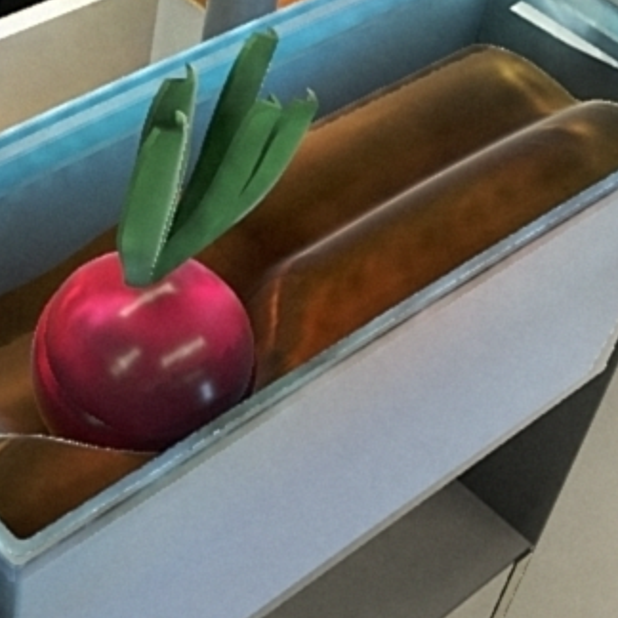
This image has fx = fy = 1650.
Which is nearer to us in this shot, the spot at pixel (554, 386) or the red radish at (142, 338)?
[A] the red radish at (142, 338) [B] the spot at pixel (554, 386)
[A]
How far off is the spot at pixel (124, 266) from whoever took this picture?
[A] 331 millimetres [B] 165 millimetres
[A]
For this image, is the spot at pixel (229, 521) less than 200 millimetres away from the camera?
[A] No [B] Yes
[A]
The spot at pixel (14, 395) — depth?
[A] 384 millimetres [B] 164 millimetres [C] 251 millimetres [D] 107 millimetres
[A]
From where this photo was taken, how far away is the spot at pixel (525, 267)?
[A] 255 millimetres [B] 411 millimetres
[B]
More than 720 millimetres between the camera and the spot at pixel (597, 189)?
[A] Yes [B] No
[B]
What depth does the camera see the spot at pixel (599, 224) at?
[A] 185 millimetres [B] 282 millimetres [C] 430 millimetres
[C]
